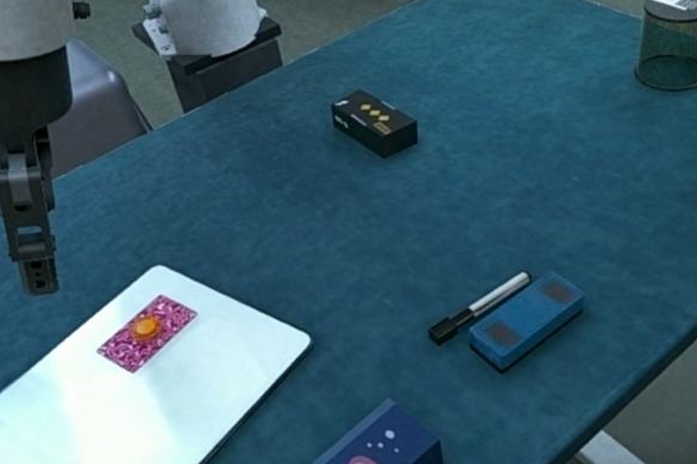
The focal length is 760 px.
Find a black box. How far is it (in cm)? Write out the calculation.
Pixel: (391, 136)
Edge pixels: (362, 144), (385, 103)
Size in pixels = √((385 − 362)² + (144 − 103)²) = 47 px
Actual size ≈ 5.9 cm
Depth = focal length × actual size / size in pixels = 760 × 5.9 / 47 = 95.4 cm
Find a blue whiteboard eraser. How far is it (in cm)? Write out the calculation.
Pixel: (544, 311)
Edge pixels: (479, 356), (573, 284)
Size in pixels = √((573 − 479)² + (356 − 284)²) = 118 px
Actual size ≈ 11.0 cm
Depth = focal length × actual size / size in pixels = 760 × 11.0 / 118 = 70.8 cm
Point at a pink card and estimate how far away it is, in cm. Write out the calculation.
Pixel: (124, 357)
Edge pixels: (114, 362), (178, 303)
Size in pixels = √((178 − 114)² + (362 − 303)²) = 87 px
Actual size ≈ 8.6 cm
Depth = focal length × actual size / size in pixels = 760 × 8.6 / 87 = 75.1 cm
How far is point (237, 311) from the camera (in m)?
0.75
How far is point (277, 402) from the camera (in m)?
0.67
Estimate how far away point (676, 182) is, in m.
0.81
